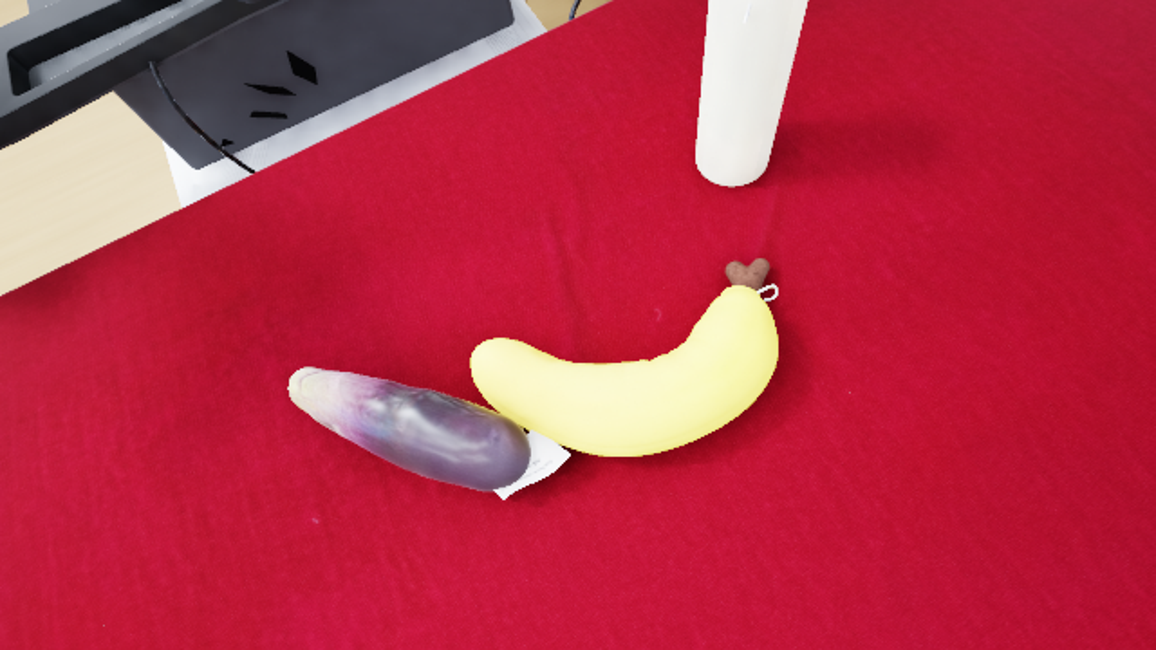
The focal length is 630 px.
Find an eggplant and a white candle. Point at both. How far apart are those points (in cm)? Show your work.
Eggplant: at (438, 436), depth ≈ 32.6 cm
White candle: at (745, 80), depth ≈ 34.3 cm
Difference in the image plane ≈ 25.0 cm
Depth difference = 34.3 - 32.6 = 1.7 cm
Total distance = √(difference in the image plane² + depth difference²) = √(25.0² + 1.7²) = 25.1 cm
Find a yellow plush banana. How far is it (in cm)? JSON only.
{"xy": [533, 385], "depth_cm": 33.5}
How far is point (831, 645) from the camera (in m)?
0.31
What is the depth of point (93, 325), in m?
0.44
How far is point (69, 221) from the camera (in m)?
1.49
